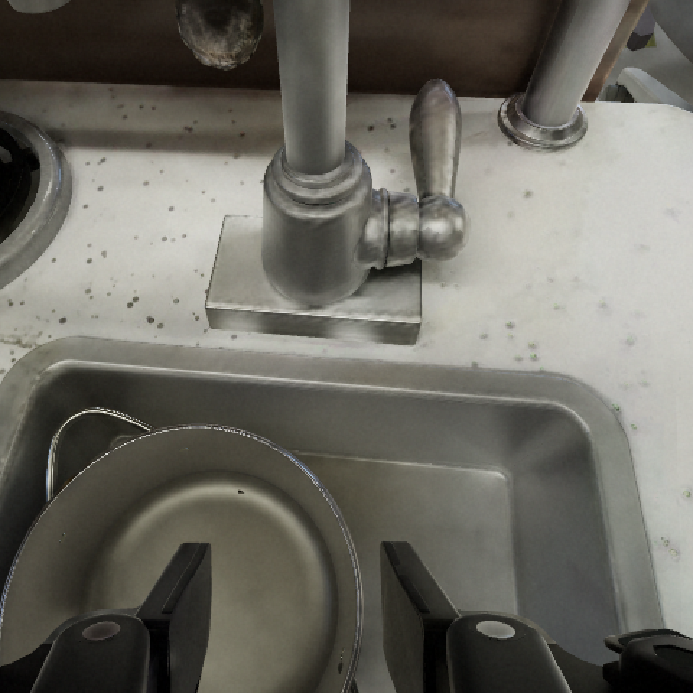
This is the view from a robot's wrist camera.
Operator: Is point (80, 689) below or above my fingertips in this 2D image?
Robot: Below.
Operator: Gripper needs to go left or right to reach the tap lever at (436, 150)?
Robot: Right.
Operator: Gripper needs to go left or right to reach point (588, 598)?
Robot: Right.
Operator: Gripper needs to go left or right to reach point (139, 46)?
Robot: Left.
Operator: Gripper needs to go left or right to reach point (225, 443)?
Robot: Left.
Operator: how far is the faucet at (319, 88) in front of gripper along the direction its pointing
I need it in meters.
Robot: 0.023 m.
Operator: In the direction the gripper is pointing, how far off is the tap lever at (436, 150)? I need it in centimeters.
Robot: 8.0 cm.
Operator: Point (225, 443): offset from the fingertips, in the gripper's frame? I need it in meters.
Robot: Left by 0.029 m; up by 0.017 m; forward by 0.113 m.
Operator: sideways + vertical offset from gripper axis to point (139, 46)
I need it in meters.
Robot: Left by 0.085 m; up by 0.228 m.
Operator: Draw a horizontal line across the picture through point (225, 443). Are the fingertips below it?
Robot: Yes.
